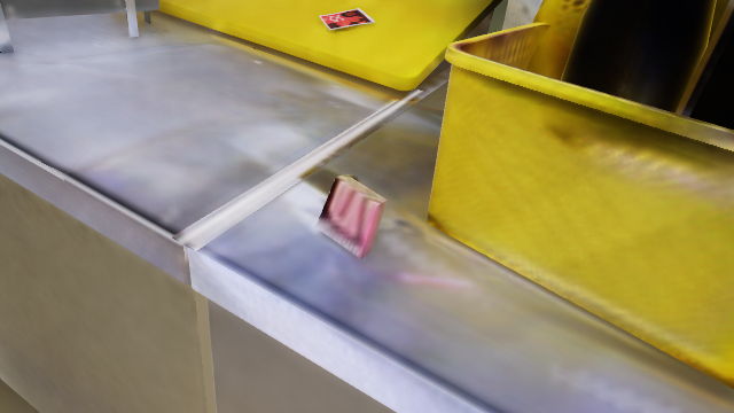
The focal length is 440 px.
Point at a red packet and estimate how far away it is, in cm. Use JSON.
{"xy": [337, 17], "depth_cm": 61.3}
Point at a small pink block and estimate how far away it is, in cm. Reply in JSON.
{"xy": [359, 220], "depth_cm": 29.6}
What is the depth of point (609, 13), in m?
0.29
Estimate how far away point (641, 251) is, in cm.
24.5
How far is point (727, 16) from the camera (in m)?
0.24
